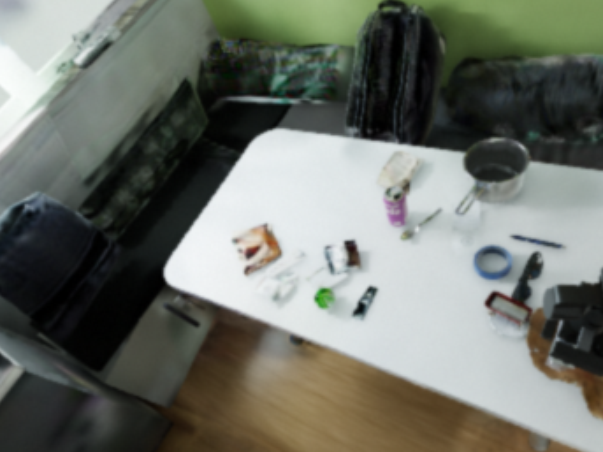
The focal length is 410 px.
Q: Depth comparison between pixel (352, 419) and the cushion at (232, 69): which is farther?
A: The cushion at (232, 69).
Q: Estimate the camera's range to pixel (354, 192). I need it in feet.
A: Roughly 4.6 feet.
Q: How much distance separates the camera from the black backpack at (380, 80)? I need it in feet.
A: Roughly 5.2 feet.
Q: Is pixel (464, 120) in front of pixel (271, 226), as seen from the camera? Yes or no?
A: No.
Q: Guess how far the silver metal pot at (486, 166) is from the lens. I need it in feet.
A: Roughly 4.2 feet.
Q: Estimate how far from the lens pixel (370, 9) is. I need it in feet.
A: Roughly 6.0 feet.
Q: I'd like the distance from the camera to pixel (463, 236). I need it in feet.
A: Roughly 3.8 feet.
